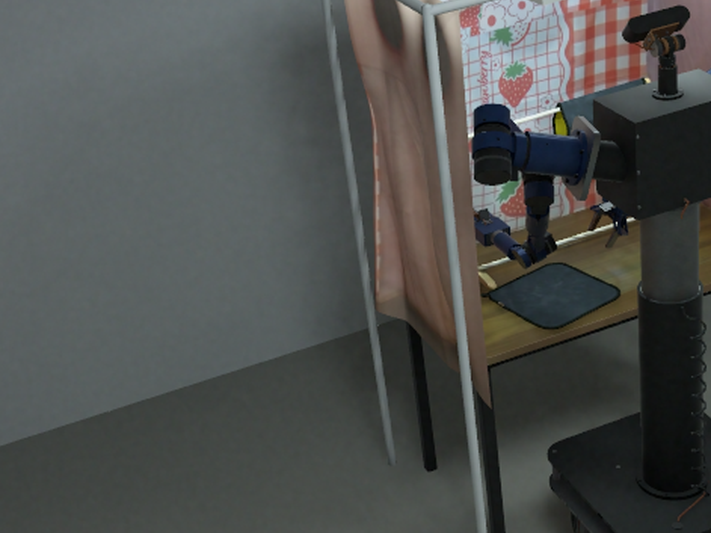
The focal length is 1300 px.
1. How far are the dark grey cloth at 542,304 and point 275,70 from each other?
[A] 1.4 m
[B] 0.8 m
[A] 1.4 m
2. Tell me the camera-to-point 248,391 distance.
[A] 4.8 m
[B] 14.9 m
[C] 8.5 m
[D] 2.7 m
[A] 4.8 m
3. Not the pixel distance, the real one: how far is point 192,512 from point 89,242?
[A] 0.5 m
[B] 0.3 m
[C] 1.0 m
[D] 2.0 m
[C] 1.0 m
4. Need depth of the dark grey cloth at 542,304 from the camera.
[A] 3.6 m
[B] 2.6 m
[A] 3.6 m
